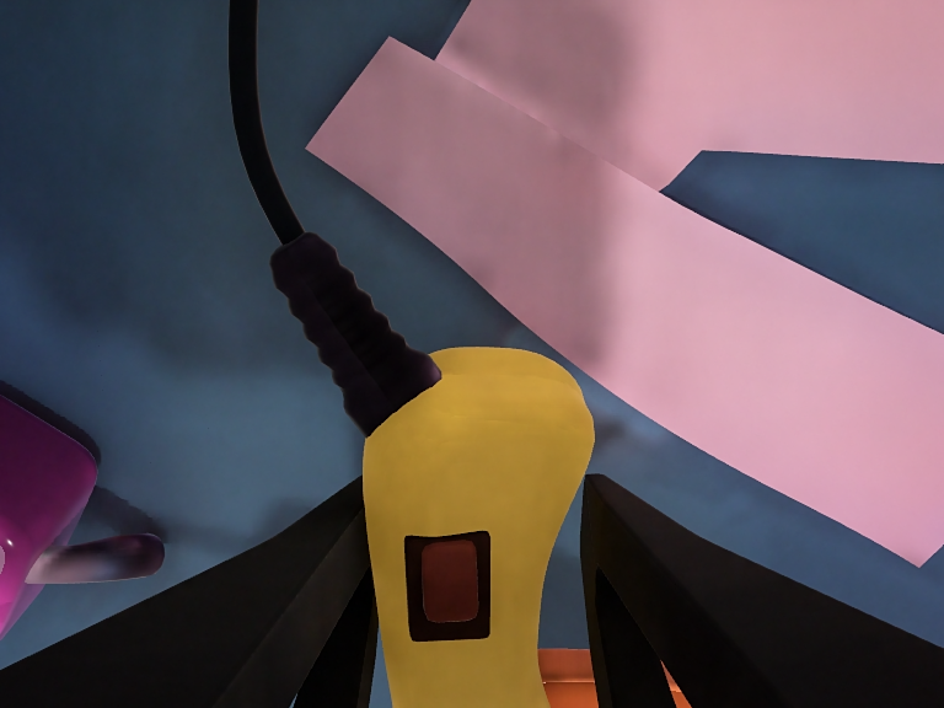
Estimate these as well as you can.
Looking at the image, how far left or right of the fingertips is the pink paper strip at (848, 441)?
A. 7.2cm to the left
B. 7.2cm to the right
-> B. 7.2cm to the right
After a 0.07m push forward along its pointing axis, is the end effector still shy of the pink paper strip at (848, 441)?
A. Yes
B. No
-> B. No
